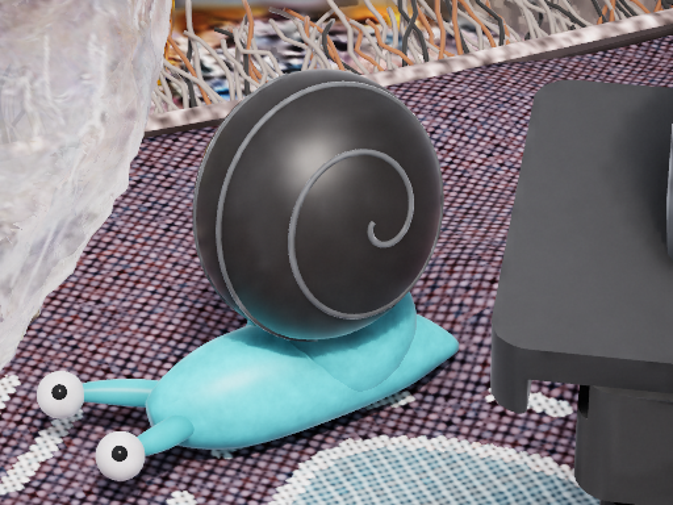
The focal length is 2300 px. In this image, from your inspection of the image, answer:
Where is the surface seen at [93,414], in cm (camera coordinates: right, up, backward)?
(-6.1, -4.1, -57.6)

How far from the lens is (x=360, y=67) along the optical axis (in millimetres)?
709

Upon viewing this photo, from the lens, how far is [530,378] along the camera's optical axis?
12.81 inches

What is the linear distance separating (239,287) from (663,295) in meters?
0.214

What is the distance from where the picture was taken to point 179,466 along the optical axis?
56.0 centimetres

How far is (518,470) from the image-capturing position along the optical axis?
21.91 inches

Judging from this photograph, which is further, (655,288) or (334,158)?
(334,158)

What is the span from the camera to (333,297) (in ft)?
1.738

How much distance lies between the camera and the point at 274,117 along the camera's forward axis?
52.6 centimetres

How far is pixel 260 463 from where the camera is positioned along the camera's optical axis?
0.561m

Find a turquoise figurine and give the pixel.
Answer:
(355, 238)

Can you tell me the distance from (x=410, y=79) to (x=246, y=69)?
51 mm

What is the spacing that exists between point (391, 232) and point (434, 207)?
0.018 meters

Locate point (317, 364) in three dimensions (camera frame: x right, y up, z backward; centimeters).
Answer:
(-0.5, -2.7, -55.5)

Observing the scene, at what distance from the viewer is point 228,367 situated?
21.66 inches

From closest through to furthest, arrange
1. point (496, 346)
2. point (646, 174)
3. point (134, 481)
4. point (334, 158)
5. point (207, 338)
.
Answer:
point (496, 346)
point (646, 174)
point (334, 158)
point (134, 481)
point (207, 338)

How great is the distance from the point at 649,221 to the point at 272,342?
8.77 inches

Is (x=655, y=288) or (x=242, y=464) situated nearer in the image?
(x=655, y=288)
